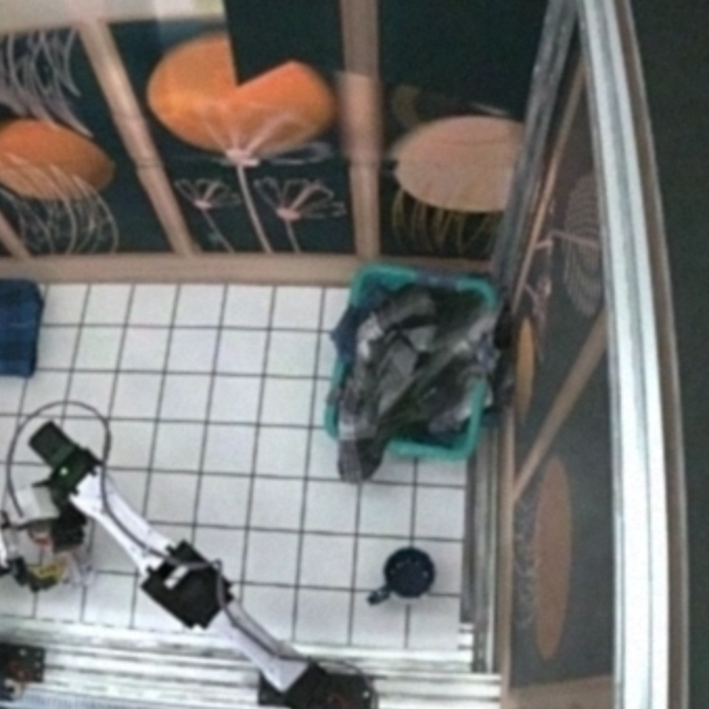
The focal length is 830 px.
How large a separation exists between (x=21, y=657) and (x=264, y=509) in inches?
21.15

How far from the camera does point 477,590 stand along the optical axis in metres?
1.453

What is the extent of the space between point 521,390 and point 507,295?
254 millimetres

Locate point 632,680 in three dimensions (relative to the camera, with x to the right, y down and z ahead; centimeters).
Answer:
(17.9, 20.5, 47.8)

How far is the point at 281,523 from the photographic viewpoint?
1468mm

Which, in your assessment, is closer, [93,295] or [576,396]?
[576,396]

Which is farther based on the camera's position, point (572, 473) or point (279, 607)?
point (279, 607)

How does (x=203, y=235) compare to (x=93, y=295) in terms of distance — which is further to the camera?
(x=93, y=295)

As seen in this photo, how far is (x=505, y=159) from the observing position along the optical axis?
126.2 centimetres

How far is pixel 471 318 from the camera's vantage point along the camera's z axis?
4.872 ft

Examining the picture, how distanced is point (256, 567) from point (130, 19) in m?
0.935

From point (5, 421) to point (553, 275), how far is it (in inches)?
43.74

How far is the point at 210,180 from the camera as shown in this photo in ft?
4.472

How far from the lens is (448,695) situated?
4.367ft

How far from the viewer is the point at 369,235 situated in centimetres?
149.7

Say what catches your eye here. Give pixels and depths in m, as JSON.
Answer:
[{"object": "plaid cloth", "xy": [404, 392], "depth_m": 1.419}, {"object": "dark blue mug", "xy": [415, 578], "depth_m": 1.410}]

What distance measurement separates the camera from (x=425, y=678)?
1.353 m

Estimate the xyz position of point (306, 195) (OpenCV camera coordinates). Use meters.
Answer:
(-0.082, -0.271, 1.393)
